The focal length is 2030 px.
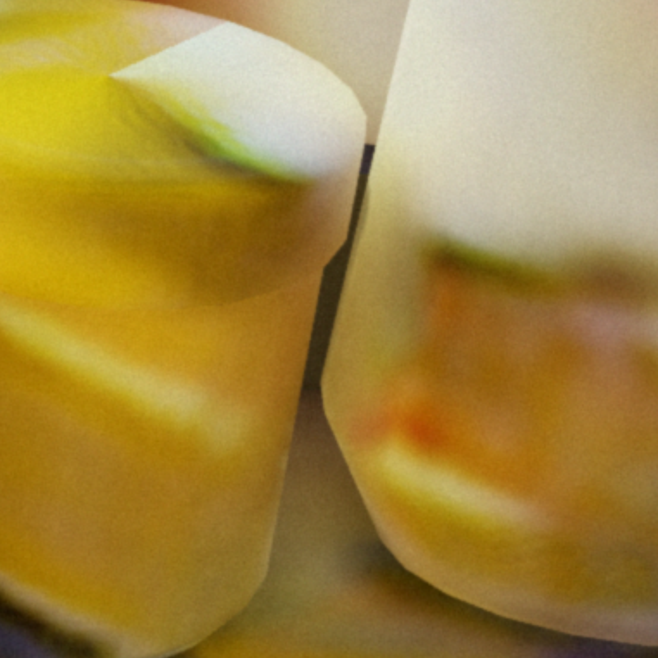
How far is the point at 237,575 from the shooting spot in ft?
1.205

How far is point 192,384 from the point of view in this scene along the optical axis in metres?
0.333

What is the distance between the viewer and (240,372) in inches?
13.35

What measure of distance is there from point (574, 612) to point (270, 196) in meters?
0.118

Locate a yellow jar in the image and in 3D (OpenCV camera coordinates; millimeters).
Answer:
(71,430), at (-42, 17, 330)

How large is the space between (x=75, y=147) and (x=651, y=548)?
0.132 metres

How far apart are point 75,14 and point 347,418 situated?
92 mm

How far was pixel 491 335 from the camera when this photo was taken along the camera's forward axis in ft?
1.191

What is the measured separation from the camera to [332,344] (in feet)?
1.310

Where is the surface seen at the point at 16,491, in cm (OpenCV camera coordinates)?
(-5.2, 2.7, 33.6)

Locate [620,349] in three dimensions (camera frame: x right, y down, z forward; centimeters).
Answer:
(5.1, 0.4, 35.7)

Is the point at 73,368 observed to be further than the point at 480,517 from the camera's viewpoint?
No

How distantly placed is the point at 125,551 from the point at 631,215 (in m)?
0.103

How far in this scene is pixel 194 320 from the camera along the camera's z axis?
327 mm

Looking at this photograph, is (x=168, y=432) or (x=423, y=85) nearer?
(x=168, y=432)

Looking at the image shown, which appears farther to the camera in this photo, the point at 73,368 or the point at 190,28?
the point at 190,28

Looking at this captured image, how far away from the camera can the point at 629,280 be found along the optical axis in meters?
0.352

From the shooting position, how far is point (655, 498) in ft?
1.213
